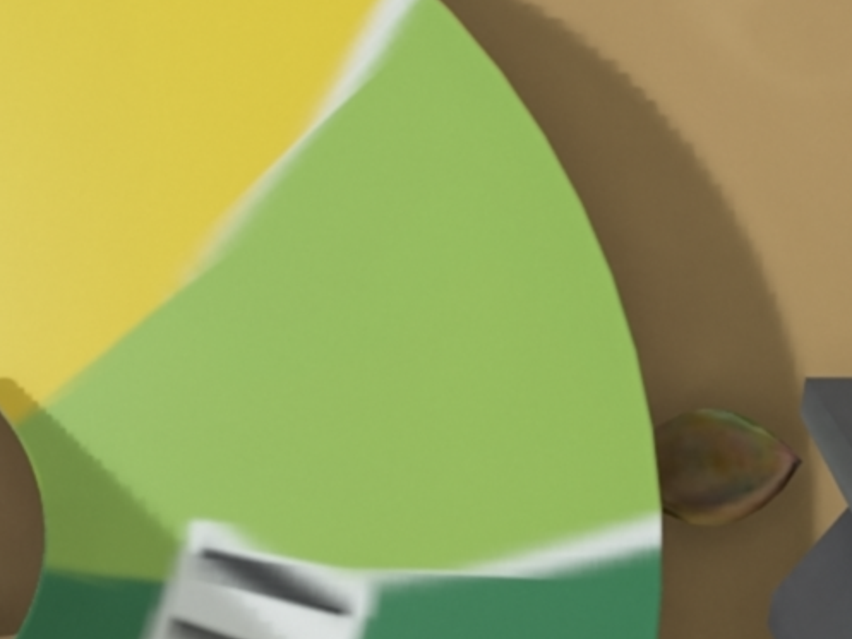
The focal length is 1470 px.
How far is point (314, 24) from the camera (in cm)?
11.2
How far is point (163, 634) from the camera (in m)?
0.11
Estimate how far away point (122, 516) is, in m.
0.11
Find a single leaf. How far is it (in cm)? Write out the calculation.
Position in the image: (696, 473)
Edge pixels: (723, 411), (735, 522)
Size in pixels = √((735 − 723)² + (522 − 411)²) = 112 px
Physical size ≈ 1.1 cm
Depth = focal length × physical size / size in pixels = 1470 × 1.1 / 112 = 14.4 cm
